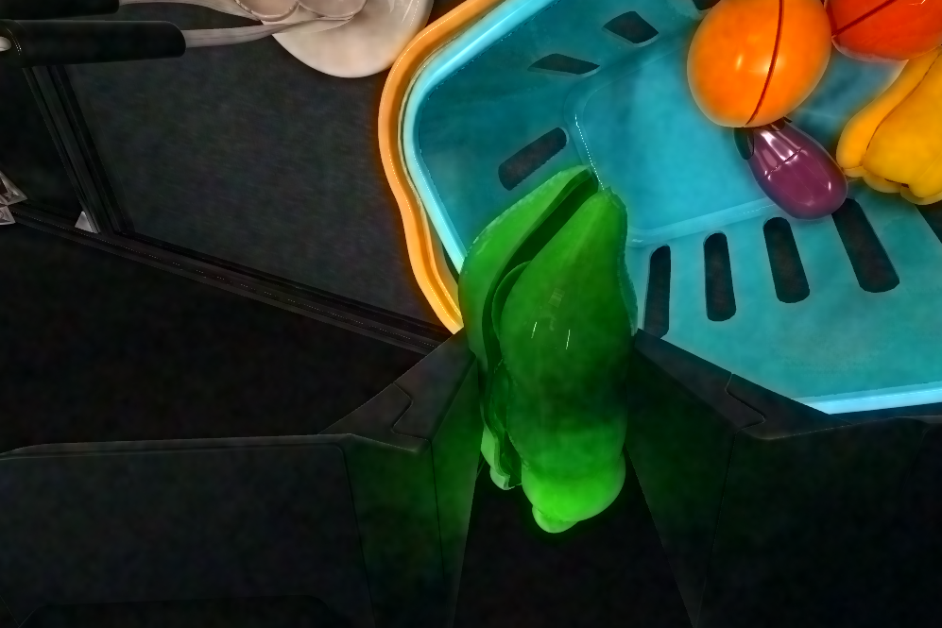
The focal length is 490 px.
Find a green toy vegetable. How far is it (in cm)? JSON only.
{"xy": [592, 314], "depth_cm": 7.2}
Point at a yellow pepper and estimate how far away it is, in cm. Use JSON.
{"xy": [907, 145], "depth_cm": 19.5}
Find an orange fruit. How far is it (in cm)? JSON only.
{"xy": [799, 14], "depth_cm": 18.7}
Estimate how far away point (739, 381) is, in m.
0.073
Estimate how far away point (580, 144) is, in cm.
29.1
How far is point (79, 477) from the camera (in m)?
0.034
